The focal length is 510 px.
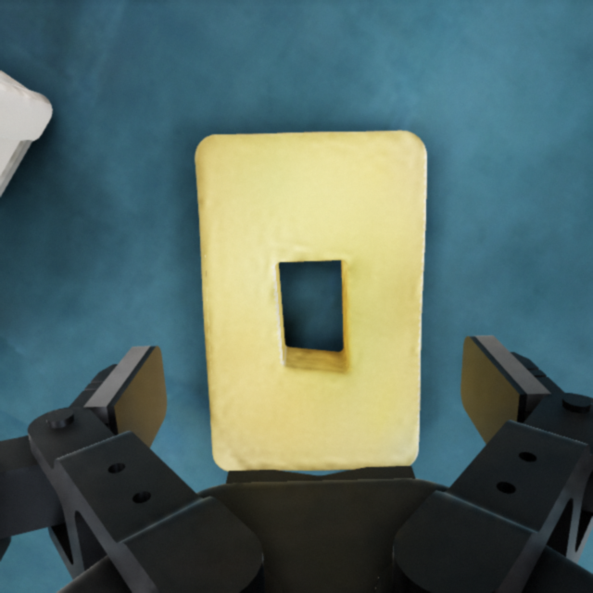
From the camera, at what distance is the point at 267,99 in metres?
0.177

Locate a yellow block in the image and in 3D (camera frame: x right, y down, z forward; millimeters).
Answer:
[346,220], at (16, -24, 161)

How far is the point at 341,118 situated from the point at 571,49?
8.0 cm

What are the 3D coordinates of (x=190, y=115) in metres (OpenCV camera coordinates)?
(-0.037, -0.063, 0.178)

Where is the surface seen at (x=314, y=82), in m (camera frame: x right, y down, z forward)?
(0.006, -0.074, 0.176)

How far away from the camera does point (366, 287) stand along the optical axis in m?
0.165

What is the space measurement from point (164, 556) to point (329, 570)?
2.1 cm

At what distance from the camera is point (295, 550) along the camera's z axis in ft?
0.224

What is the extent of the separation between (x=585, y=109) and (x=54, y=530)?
199 mm

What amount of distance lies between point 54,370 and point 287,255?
0.106 m

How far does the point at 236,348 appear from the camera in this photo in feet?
0.557

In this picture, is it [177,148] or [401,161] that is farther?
[177,148]

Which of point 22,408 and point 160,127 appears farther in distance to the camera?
point 22,408

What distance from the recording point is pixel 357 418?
0.175 metres

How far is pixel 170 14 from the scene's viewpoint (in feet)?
0.564

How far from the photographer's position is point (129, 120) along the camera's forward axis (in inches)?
7.04

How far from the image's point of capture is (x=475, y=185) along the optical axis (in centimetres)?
18.3
